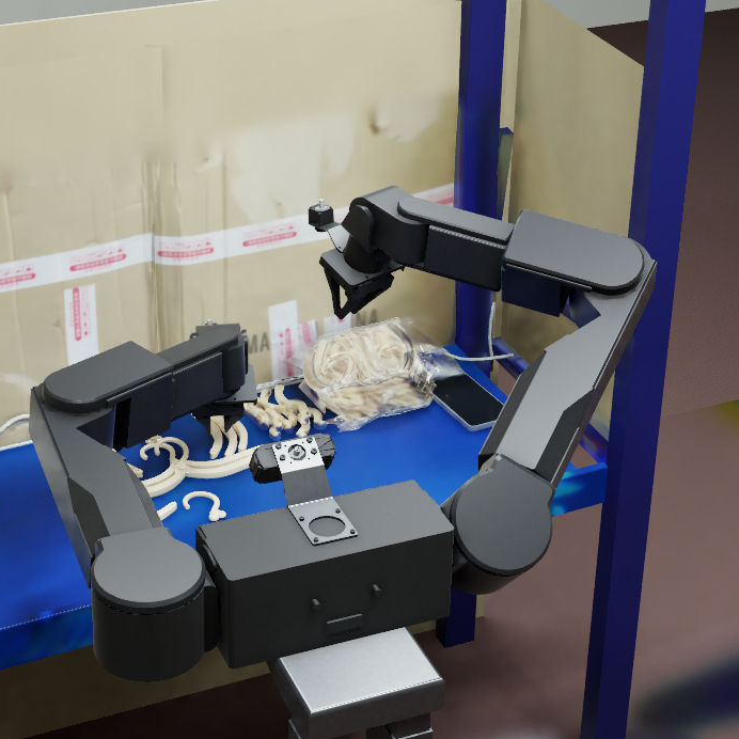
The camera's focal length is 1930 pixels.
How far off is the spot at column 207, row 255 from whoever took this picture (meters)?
2.7
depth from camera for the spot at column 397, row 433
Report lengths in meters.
2.8
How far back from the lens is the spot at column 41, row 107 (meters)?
2.5
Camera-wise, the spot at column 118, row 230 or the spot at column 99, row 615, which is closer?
spot at column 99, row 615
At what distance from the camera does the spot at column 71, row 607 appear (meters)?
2.4
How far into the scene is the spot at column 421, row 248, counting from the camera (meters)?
2.4
